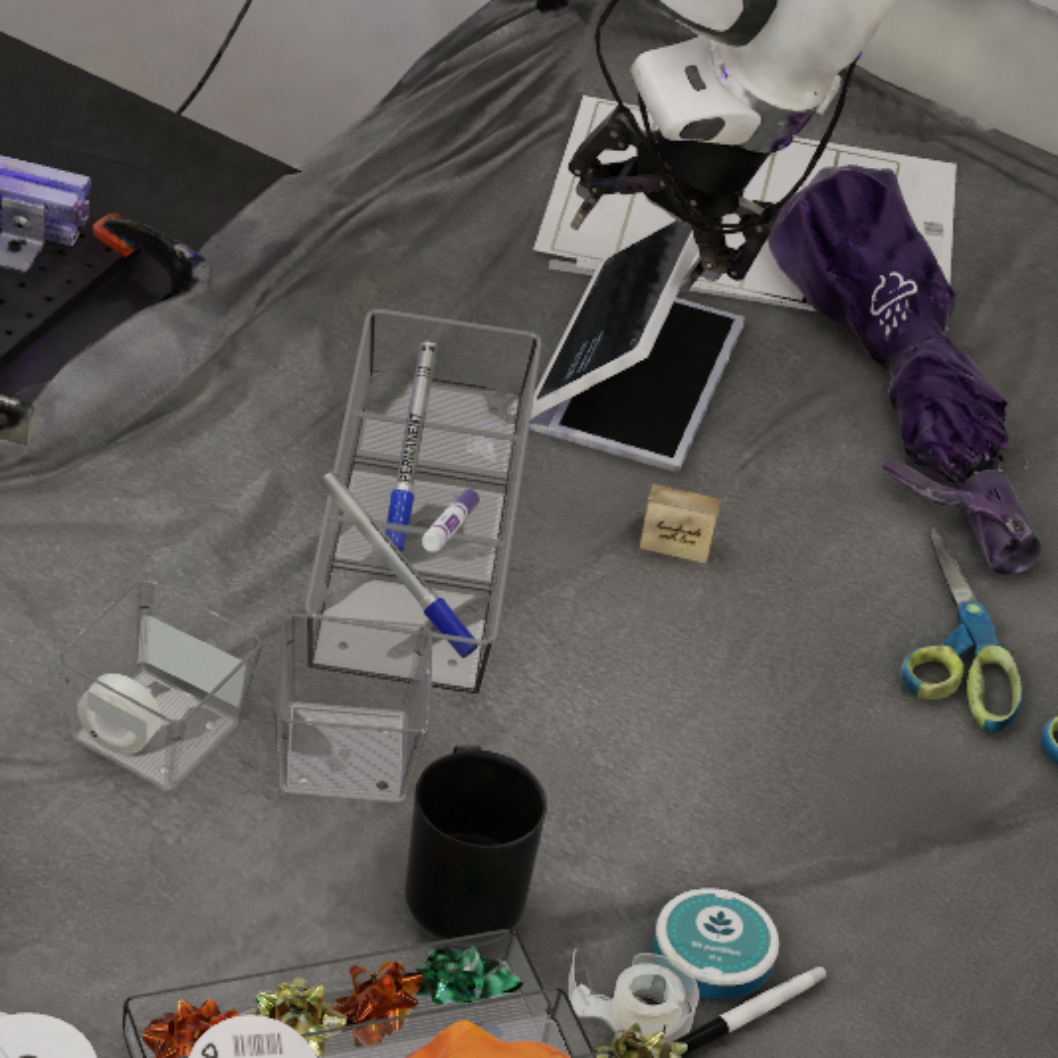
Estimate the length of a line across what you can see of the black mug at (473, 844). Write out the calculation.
True size ≈ 7.9 cm
Edges: (410, 837), (536, 851)
Apparent size = √((536 − 410)² + (851 − 837)²) = 127 px
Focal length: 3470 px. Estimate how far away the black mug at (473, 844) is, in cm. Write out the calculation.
Depth = focal length × true size ÷ apparent size = 3470 × 7.9 ÷ 127 = 215.9 cm
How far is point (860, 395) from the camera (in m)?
2.628
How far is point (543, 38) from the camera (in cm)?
292.2
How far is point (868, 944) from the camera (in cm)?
223.5
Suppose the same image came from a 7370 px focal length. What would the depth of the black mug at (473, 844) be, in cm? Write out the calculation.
Depth = focal length × true size ÷ apparent size = 7370 × 7.9 ÷ 127 = 458.4 cm
